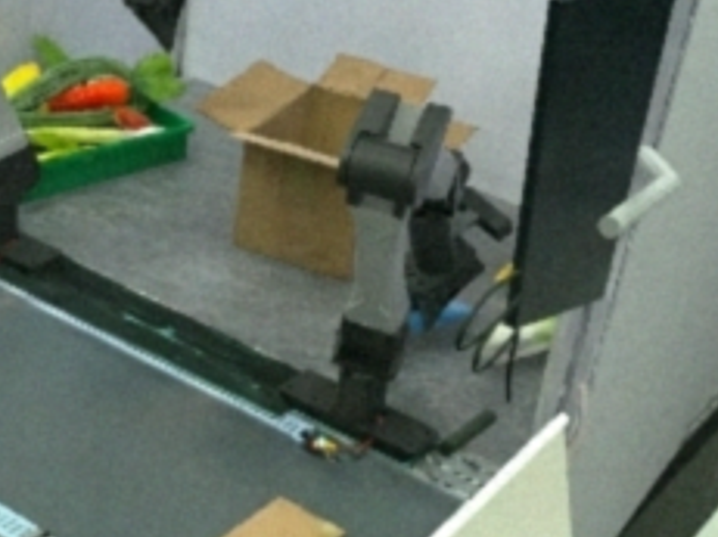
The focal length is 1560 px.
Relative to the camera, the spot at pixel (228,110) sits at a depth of 2.25 m.
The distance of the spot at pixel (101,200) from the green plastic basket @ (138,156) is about 0.12 m.
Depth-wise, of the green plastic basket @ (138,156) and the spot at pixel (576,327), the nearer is the spot at pixel (576,327).
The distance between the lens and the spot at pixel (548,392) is 1.50 m.
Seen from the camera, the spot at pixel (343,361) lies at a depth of 1.87 m.
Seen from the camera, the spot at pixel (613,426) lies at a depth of 1.73 m.
